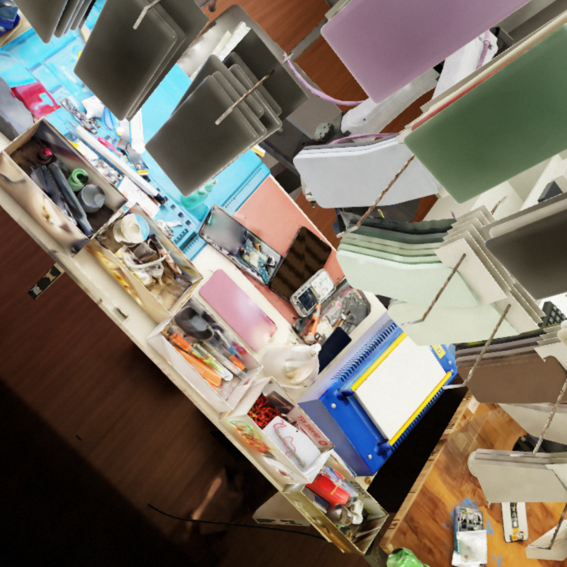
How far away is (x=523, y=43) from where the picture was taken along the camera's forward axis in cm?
53.6

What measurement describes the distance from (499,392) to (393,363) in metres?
0.355

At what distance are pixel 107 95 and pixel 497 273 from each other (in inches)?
18.73

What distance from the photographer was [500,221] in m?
0.622

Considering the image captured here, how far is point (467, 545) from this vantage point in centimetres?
131.0

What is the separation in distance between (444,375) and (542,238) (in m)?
0.790

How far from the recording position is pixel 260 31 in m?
1.997

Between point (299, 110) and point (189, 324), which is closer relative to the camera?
point (189, 324)

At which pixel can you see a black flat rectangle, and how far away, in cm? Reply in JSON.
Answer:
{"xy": [339, 335], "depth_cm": 131.3}

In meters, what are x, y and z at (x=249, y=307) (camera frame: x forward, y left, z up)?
(1.255, 0.064, -0.044)

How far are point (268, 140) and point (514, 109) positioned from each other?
34.39 inches

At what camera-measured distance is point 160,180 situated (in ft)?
4.026

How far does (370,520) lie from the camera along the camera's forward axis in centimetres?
126.4

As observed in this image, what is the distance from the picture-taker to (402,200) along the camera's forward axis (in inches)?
32.31

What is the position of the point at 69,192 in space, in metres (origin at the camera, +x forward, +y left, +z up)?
(1.066, 0.337, 0.143)

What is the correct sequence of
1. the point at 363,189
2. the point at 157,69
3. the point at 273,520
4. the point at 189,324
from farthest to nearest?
1. the point at 273,520
2. the point at 189,324
3. the point at 363,189
4. the point at 157,69

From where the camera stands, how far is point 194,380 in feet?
3.721

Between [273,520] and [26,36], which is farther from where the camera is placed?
[273,520]
